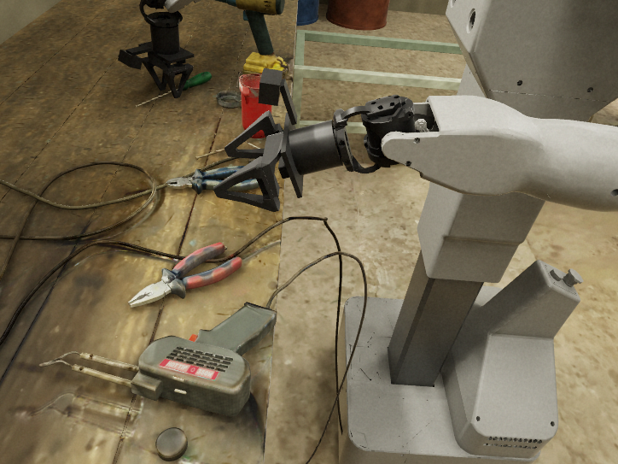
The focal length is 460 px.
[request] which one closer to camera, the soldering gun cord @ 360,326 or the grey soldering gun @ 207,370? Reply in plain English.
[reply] Of the soldering gun cord @ 360,326 and the grey soldering gun @ 207,370, the shallower in depth is the grey soldering gun.
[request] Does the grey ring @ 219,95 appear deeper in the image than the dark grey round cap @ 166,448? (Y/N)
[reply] Y
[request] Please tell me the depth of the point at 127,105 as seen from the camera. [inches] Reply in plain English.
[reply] In this image, the depth of the point at 127,105 is roughly 40.3 inches.
